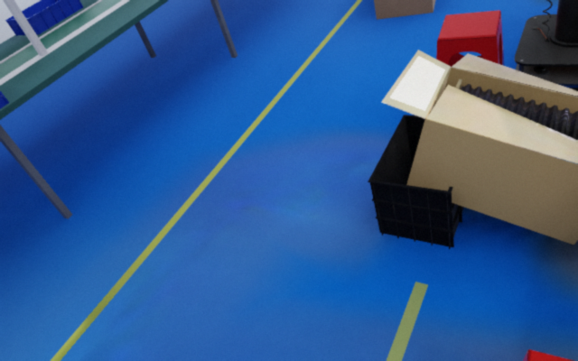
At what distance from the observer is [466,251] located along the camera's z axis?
1850 millimetres

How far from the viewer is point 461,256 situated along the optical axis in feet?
6.031

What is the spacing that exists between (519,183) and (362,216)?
29.50 inches

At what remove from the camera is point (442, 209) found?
5.768ft

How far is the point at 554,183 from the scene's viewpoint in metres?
1.497

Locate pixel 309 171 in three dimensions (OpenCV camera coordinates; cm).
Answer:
(11.0, -5.1, 249.2)

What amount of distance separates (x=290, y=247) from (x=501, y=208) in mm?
912

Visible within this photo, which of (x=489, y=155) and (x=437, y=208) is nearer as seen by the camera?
(x=489, y=155)

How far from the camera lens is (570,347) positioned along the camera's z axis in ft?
4.853

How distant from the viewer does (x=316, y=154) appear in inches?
101.66

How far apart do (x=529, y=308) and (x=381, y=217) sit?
63.9 centimetres

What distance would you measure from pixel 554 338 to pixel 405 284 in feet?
1.706

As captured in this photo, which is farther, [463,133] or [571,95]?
[571,95]

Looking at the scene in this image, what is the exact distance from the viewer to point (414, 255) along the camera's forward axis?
1.899 meters

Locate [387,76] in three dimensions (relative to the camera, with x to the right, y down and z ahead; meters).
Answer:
(0.648, -0.684, 3.008)

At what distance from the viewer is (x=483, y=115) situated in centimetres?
157.1

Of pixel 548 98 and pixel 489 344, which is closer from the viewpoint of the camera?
pixel 489 344

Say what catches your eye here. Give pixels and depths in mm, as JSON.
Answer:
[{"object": "open tan cardboard box", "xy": [476, 159], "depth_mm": 1569}]
